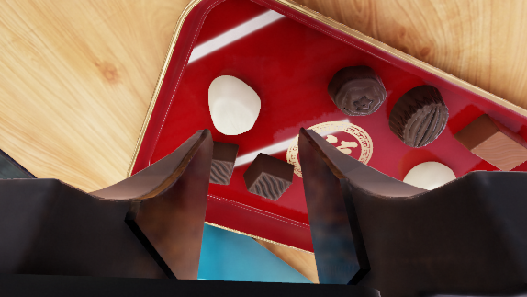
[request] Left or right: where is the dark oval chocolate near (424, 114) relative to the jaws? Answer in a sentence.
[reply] Compared with the jaws, the dark oval chocolate near (424, 114) is off to the right.
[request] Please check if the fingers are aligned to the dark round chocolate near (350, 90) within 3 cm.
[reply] Nope.
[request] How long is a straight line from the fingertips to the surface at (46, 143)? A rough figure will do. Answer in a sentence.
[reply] Right now, the surface at (46, 143) is 16 cm from the gripper tips.
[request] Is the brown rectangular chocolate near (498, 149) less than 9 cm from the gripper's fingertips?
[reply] Nope.
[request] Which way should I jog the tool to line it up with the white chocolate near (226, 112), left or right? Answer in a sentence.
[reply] Aligning the TCP with the white chocolate near (226, 112) requires a shift to the left.
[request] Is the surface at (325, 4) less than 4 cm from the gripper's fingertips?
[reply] Nope.
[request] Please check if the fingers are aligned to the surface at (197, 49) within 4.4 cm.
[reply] Yep.
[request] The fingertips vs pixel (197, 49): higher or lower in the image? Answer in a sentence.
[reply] In the image, the fingertips appear lower than pixel (197, 49).
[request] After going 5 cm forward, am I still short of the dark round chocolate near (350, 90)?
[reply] Nope.
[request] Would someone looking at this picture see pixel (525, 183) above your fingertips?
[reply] Nope.
